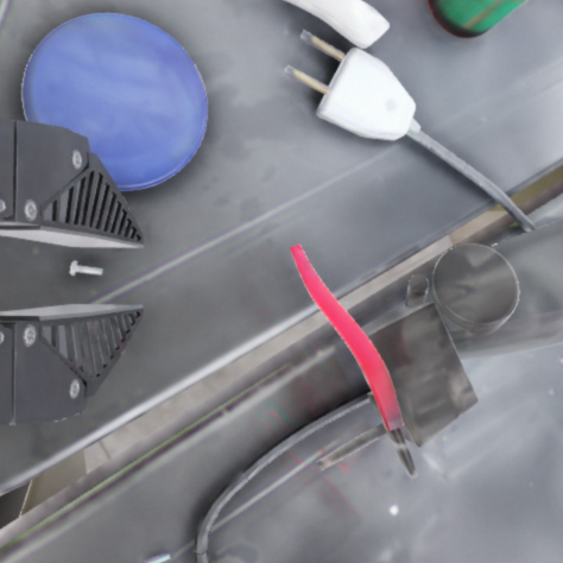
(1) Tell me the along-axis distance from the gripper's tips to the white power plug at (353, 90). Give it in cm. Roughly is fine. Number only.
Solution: 5
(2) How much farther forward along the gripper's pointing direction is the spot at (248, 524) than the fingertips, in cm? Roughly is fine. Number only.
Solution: 5
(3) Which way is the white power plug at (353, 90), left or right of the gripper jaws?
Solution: right
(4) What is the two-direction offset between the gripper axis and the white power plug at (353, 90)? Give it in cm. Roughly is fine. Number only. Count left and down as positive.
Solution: [-9, -8]
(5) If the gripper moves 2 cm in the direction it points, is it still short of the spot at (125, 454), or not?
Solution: Yes
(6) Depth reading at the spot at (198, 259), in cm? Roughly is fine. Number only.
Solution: 24
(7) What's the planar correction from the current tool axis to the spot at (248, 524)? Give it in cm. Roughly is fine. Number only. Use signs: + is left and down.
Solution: [-4, 11]
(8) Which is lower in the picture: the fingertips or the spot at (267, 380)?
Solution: The spot at (267, 380)
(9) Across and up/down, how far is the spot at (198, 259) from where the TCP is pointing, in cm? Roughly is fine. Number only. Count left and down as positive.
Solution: [-2, -1]
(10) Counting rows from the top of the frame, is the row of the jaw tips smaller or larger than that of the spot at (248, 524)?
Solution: Smaller
